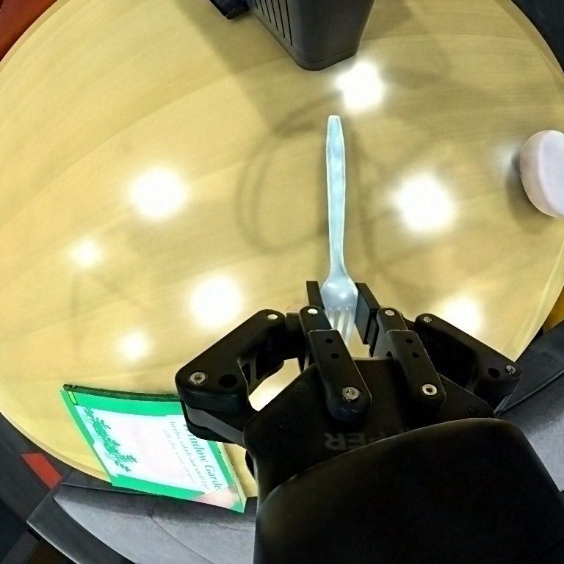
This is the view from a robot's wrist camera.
the utensil at (341, 292) depth (from camera) (cm): 15.9
pixel (261, 335) depth (from camera) (cm): 10.9
pixel (446, 291) depth (from camera) (cm): 21.0
pixel (236, 27) depth (from camera) (cm): 17.1
pixel (542, 257) depth (from camera) (cm): 19.0
pixel (109, 452) depth (from camera) (cm): 29.8
deeper of pixel (165, 293) and pixel (376, 190): pixel (165, 293)
